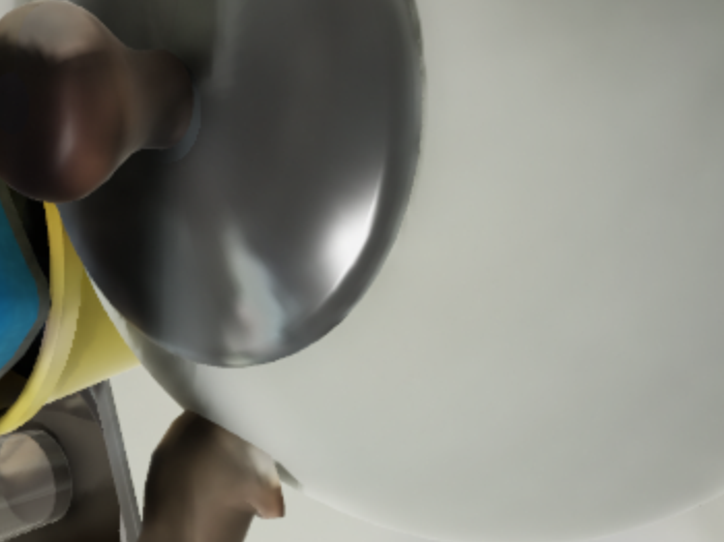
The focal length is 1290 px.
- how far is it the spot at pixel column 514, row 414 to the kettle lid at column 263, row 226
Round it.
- 5 centimetres
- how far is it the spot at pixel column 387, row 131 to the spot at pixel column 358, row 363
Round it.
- 4 centimetres
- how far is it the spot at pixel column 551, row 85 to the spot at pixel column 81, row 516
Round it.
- 60 centimetres
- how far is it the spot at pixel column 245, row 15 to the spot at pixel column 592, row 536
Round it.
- 12 centimetres
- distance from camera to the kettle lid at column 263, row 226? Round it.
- 20 centimetres
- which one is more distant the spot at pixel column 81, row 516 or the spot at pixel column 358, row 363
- the spot at pixel column 81, row 516
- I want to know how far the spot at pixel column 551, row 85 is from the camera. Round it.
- 19 centimetres
